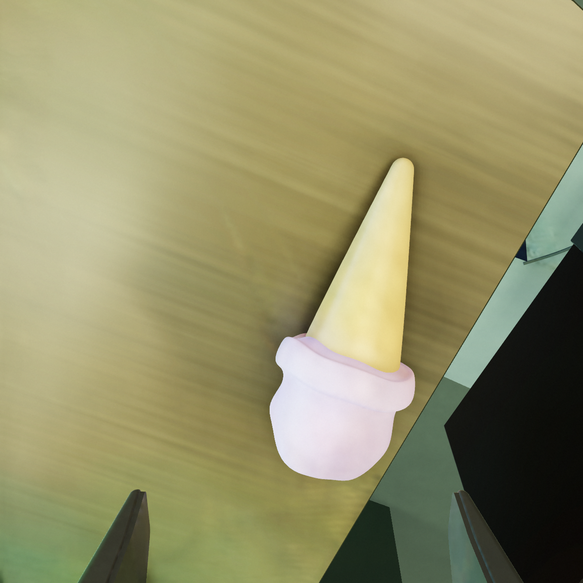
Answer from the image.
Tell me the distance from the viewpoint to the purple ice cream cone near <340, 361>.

Somewhere near 6.9 in.

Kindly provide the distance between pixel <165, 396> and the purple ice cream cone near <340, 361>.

2.9 in

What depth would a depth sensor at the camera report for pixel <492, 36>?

Somewhere near 6.7 in.

